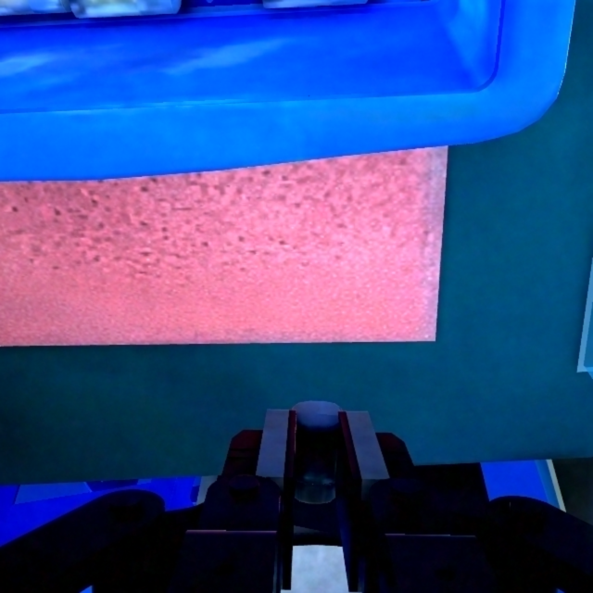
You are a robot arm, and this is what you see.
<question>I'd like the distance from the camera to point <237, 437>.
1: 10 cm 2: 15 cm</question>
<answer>2</answer>
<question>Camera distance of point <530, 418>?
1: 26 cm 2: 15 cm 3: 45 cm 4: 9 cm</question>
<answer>1</answer>
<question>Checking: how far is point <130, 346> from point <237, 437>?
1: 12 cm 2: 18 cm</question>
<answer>1</answer>
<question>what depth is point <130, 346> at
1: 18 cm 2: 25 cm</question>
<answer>2</answer>
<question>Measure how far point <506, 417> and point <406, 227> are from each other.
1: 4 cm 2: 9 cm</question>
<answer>2</answer>
